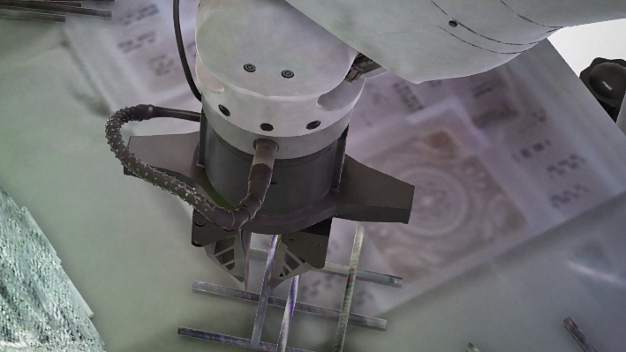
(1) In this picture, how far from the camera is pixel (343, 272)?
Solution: 118.2cm
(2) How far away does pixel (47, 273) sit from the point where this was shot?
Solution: 116.7cm
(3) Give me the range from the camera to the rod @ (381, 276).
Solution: 118.1cm
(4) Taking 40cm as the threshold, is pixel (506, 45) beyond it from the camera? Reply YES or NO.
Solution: YES
